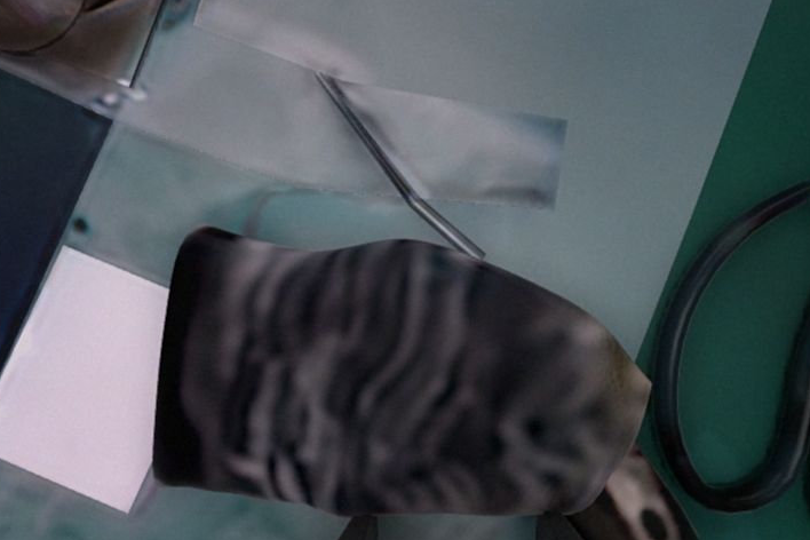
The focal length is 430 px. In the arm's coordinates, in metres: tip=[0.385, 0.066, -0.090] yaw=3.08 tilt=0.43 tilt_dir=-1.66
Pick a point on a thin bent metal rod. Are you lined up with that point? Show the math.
Thin bent metal rod: at (461, 245)
Going straight down, the gripper lands at: (455, 503)
Offset right in the image ≈ 0.002 m
Offset up in the image ≈ 0.070 m
Image right, in the arm's axes = (cos(yaw), sin(yaw)) = (cos(3.08), sin(3.08)) = (-0.998, 0.062)
Image up, in the arm's axes = (-sin(yaw), cos(yaw)) = (-0.062, -0.998)
Move = offset right · image right + offset up · image up = 0.002 · (-0.998, 0.062) + 0.070 · (-0.062, -0.998) = (-0.006, -0.070) m
New position = tip + move = (0.385, 0.066) + (-0.006, -0.070) = (0.379, -0.004) m
Length of the move = √((-0.006)² + (-0.070)²) = 0.070 m
Lined up (within 0.02 m)? 0.070 ≥ 0.02, so no
